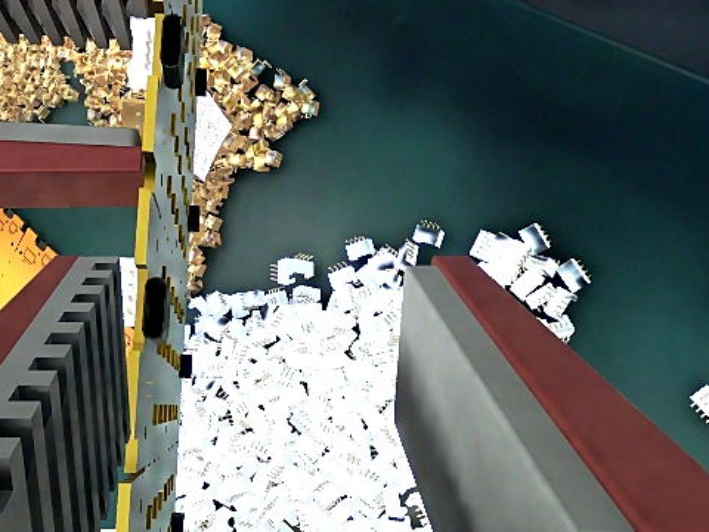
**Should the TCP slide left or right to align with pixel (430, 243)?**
right

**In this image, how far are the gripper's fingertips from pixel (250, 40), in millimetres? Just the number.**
307

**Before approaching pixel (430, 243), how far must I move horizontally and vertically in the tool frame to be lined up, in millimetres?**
right: 68; down: 50

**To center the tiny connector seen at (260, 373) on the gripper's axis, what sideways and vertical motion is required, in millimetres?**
right: 2; down: 111

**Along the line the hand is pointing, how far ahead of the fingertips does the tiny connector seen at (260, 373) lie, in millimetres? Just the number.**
205

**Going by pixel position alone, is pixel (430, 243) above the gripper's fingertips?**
yes

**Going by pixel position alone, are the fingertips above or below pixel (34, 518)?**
above

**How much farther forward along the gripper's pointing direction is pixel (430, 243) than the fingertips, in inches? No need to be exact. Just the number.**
8

